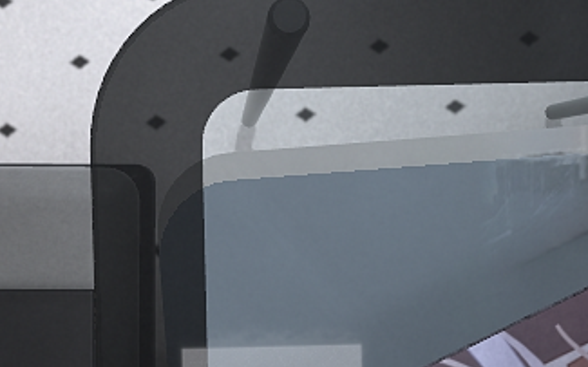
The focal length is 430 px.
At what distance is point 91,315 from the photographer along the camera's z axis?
443mm

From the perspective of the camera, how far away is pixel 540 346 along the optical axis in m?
0.265

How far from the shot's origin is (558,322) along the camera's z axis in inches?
10.52

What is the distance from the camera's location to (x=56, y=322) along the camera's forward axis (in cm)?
43.6

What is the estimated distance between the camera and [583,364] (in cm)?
27.0

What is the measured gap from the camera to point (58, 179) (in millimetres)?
450

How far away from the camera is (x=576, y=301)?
0.269 m
